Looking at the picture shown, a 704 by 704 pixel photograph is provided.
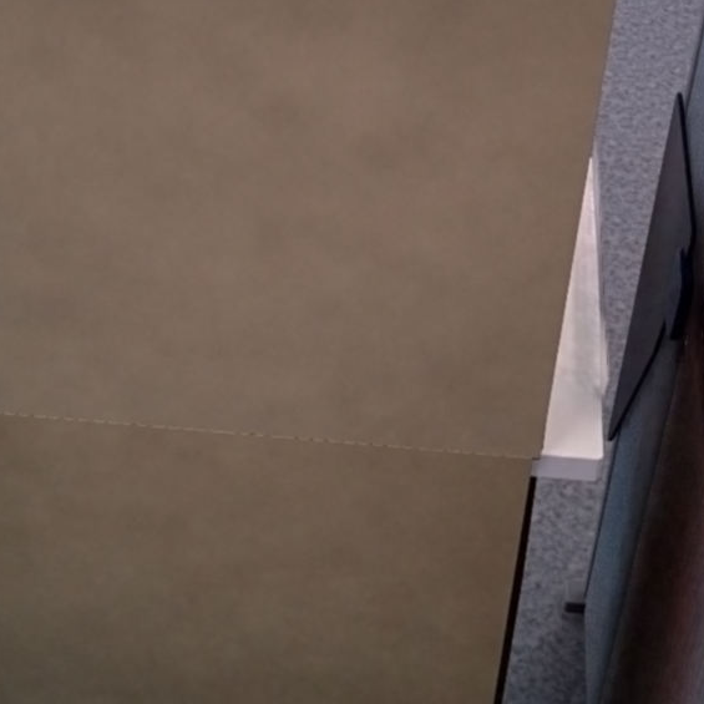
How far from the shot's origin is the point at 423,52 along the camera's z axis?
78.3cm

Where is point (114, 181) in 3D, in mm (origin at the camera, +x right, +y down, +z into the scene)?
(-117, -84, 848)

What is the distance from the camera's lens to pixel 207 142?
82.8 centimetres

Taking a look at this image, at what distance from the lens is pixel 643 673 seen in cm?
127.8

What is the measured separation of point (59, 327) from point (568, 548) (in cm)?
93.6

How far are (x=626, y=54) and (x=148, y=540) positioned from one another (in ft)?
5.11

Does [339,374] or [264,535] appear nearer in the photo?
[339,374]

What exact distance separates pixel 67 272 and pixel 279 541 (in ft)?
0.75

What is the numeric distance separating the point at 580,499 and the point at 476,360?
3.007ft

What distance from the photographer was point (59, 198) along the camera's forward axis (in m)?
0.86

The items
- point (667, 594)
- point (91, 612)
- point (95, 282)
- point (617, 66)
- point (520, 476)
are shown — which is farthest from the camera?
point (617, 66)

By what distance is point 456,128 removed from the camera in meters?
0.81

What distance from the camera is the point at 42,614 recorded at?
109.1 cm

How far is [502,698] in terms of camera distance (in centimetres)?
156.3

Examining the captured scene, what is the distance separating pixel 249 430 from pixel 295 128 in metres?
0.21

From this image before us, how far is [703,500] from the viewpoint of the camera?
109.0cm

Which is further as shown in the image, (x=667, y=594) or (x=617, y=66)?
(x=617, y=66)

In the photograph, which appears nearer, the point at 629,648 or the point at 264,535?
the point at 264,535

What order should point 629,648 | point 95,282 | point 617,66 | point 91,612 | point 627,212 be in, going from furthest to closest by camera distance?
point 617,66, point 627,212, point 629,648, point 91,612, point 95,282

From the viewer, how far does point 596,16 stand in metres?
0.76

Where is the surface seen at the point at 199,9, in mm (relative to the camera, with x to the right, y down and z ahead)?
(-68, -154, 777)

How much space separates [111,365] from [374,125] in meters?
0.22

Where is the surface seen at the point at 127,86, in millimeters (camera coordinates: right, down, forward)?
(-105, -124, 809)
